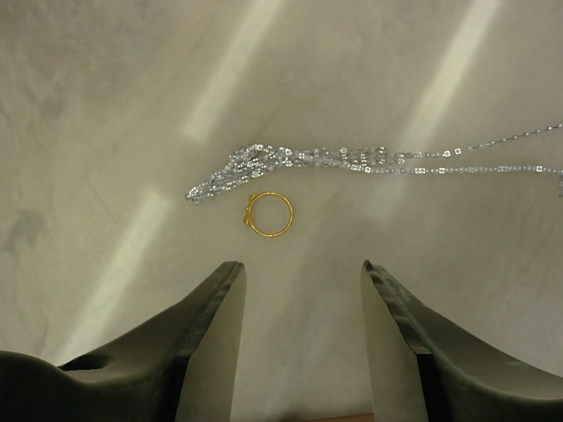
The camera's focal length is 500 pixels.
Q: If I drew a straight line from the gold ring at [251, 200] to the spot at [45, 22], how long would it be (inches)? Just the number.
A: 5
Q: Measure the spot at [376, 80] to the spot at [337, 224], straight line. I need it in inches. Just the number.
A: 3
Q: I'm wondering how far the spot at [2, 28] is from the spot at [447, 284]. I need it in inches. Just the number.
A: 9
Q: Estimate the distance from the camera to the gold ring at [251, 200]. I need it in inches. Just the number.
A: 8
